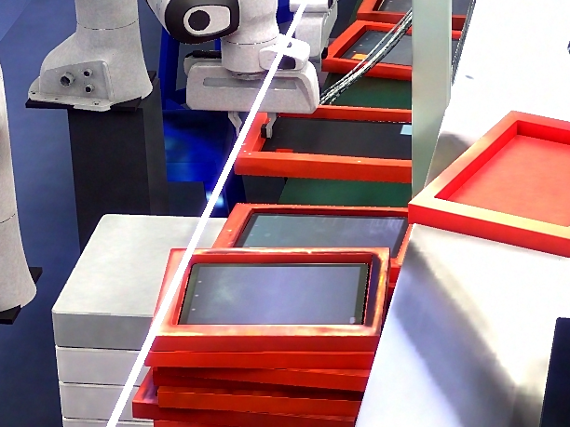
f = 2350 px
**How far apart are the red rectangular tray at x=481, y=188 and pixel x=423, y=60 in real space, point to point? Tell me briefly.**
Just about 0.9 feet.

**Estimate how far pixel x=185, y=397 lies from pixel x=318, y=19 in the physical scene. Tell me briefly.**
approx 3.1 feet

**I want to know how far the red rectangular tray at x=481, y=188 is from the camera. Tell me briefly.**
The depth is 9.0 feet.

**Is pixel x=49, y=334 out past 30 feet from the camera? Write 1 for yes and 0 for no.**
0

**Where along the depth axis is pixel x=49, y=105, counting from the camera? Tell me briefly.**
I'd estimate 13.8 feet.

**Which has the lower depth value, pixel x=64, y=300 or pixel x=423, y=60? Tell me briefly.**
Pixel x=423, y=60 is nearer the lens.

